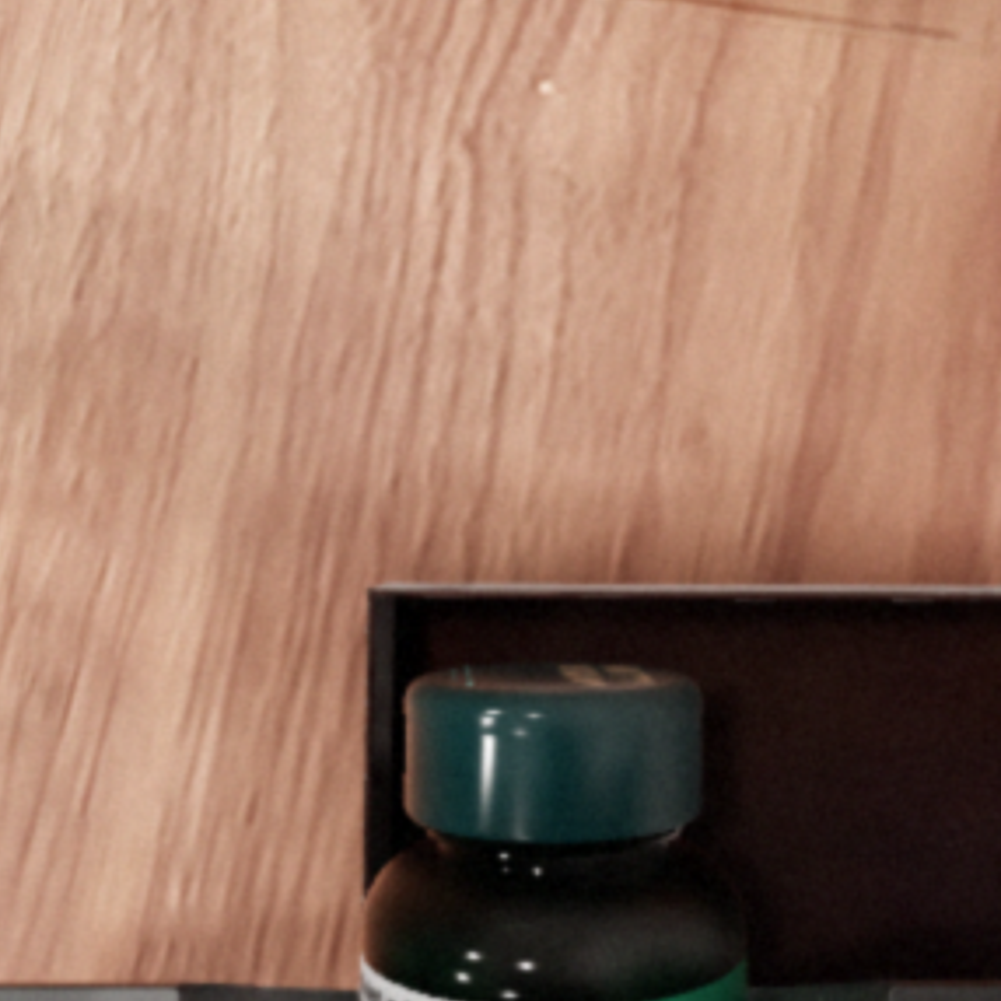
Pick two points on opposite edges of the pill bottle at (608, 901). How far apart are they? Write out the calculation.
Real span ≈ 4.6 cm
Edge pixels: (364, 901), (742, 901)
Span in pixels = 742 − 364 = 378 px
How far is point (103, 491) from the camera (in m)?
0.206
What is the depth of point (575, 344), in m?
0.208
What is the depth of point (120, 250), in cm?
21.0
